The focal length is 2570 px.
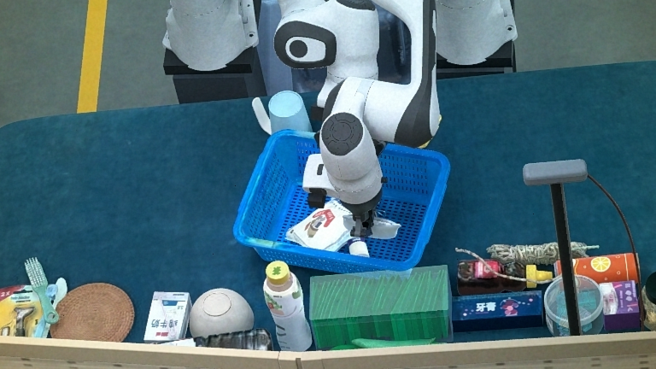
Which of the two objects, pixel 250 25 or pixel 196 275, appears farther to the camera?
pixel 250 25

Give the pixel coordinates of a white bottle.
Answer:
(289, 313)

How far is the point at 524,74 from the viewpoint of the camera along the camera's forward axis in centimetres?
485.3

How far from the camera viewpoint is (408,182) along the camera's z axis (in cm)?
467.7

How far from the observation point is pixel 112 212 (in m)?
4.771

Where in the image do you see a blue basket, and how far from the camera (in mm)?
(287,156), 4725 mm

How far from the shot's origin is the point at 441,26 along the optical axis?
4828mm

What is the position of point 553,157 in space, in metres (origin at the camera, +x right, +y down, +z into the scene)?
(0.414, -0.049, 4.719)

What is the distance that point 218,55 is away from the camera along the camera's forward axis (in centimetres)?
491.4

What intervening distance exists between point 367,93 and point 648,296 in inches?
24.47

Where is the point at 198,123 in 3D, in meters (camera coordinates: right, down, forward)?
(-0.245, -0.116, 4.879)

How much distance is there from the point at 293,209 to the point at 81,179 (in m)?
0.419

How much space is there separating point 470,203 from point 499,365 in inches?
53.47

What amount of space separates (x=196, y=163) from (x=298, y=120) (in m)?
0.221

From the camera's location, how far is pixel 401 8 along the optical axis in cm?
419.9

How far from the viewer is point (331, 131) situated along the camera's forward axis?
163.28 inches

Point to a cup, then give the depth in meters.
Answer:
[294,110], 4.733 meters

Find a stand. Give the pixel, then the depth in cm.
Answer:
(558, 175), 361.5 cm

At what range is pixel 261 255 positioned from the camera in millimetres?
4626

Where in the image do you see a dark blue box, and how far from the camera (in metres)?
[478,313], 4.475 metres

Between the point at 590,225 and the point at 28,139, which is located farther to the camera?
the point at 28,139
